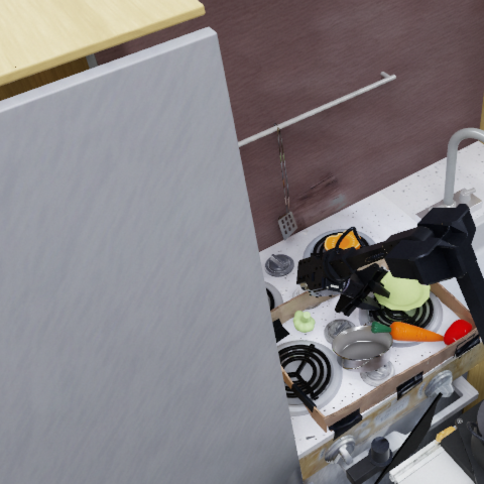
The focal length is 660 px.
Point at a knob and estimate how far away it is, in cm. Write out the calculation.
Position in the image: (277, 264)
Opposite edges: (264, 265), (294, 265)
Apparent size = 294 − 264 = 30 px
Actual size ≈ 5.4 cm
Distance = focal length × actual size / apparent size = 660 × 5.4 / 30 = 118.8 cm
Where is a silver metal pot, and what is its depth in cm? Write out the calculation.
Position in the image: (354, 348)
Opposite edges: (335, 357), (393, 338)
Apparent size = √((393 − 335)² + (357 − 338)²) = 61 px
Actual size ≈ 9.3 cm
Distance = focal length × actual size / apparent size = 660 × 9.3 / 61 = 100.6 cm
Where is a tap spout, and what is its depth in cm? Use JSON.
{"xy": [452, 147], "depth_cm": 114.4}
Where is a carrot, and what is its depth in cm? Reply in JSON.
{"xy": [403, 333], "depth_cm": 102.1}
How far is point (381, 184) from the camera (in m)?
1.321
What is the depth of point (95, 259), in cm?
51.6
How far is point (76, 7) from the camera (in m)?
0.471
